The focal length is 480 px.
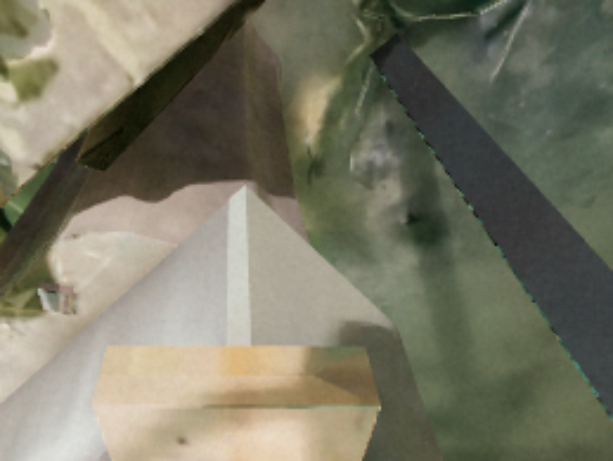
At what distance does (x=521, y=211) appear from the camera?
1.588ft

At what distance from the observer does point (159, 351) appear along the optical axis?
4.93 inches

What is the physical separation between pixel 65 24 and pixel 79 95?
2.8cm

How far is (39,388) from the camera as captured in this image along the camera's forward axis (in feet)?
0.951

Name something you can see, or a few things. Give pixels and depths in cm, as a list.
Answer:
- pale wooden block (252, 417): 11.6 cm

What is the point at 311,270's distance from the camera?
26.4 cm

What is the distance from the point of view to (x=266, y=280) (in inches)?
8.25

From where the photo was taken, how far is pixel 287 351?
131 mm

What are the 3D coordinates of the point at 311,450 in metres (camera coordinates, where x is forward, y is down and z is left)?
(0.127, 0.062, 0.000)

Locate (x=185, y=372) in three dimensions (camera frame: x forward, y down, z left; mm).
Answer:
(120, 39, 33)

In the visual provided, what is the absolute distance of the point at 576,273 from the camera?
40.9 cm

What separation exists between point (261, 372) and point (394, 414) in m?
0.134

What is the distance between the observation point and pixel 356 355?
13.2cm
